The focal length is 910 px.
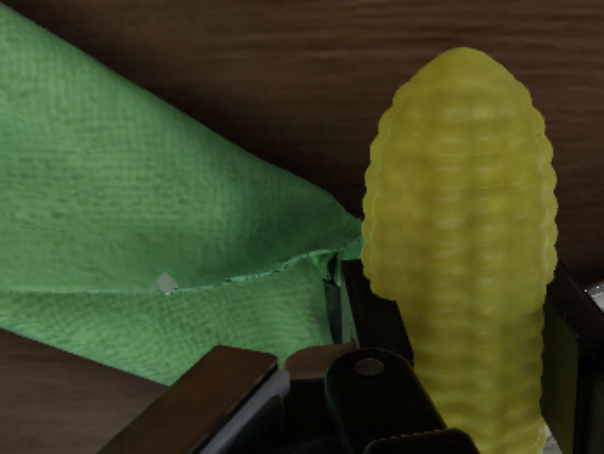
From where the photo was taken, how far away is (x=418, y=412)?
113 mm

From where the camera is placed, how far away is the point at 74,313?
23.3 cm

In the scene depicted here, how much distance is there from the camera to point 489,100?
0.137m

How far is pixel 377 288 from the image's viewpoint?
15.0 cm

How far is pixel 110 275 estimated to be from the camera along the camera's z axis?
0.214m

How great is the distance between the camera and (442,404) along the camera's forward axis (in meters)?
0.150

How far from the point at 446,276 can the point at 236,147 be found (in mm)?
92

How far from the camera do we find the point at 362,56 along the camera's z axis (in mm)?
224

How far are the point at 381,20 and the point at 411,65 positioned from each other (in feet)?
0.045

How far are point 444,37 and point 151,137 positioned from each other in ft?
0.246

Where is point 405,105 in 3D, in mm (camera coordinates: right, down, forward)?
(16, -19, 143)

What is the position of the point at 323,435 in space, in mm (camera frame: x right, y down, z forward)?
(3, 27, 120)

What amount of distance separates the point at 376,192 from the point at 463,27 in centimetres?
8.8

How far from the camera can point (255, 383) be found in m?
0.113

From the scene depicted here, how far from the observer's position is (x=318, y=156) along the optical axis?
23.3cm

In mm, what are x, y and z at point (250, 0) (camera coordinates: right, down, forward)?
(-12, -54, 217)

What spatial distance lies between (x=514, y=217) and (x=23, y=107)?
119mm
